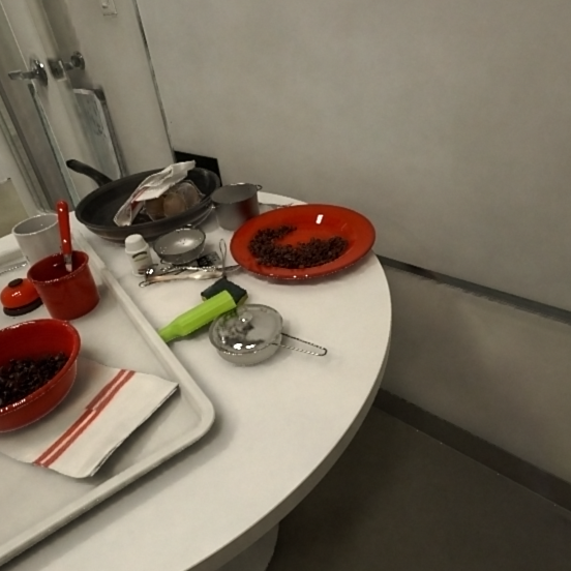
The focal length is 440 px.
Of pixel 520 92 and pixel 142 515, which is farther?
pixel 520 92

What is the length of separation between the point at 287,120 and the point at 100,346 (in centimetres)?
66.3

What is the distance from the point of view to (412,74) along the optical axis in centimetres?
76.9

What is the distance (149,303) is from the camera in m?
0.702

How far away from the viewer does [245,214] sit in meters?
0.846

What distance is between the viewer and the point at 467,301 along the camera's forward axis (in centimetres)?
95.5

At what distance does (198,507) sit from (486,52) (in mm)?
745

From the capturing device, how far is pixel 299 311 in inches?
25.32

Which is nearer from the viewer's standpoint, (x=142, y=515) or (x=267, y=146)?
(x=142, y=515)

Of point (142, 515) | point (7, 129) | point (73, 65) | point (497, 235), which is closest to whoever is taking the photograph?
point (142, 515)

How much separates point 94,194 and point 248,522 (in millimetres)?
819

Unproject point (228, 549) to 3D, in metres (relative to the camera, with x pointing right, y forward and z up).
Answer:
(-0.051, 0.398, -0.232)

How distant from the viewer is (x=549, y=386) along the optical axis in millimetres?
934

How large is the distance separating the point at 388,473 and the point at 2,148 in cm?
214.7

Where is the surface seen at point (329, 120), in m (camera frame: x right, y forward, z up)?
(0.094, 0.930, 0.357)

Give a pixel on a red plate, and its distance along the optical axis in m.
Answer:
(309,220), 0.854 m

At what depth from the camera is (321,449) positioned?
45.9 centimetres

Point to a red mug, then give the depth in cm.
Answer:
(64, 305), 65.7 cm

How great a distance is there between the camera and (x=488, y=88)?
2.308ft
